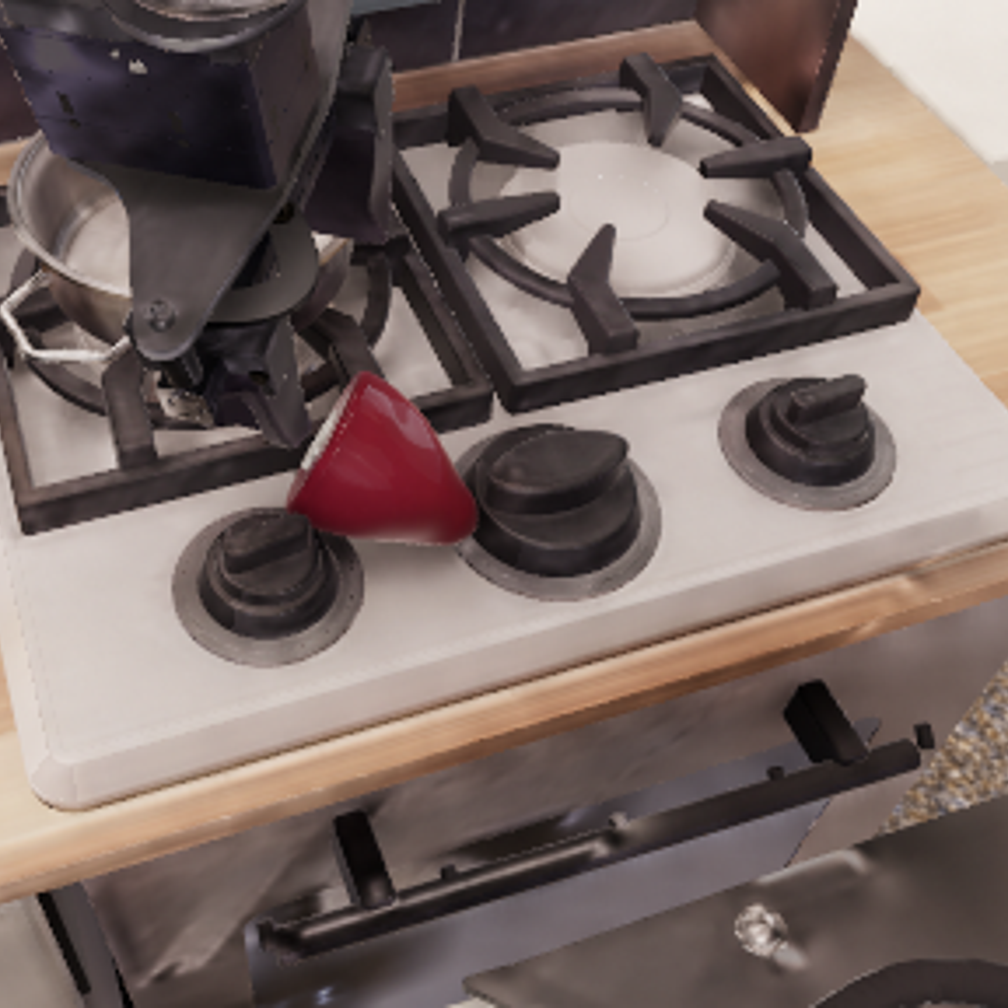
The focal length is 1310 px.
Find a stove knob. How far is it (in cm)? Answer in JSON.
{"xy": [565, 509], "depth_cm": 33.7}
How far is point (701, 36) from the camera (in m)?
0.520
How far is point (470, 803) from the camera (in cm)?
38.6
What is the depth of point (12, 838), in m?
0.305
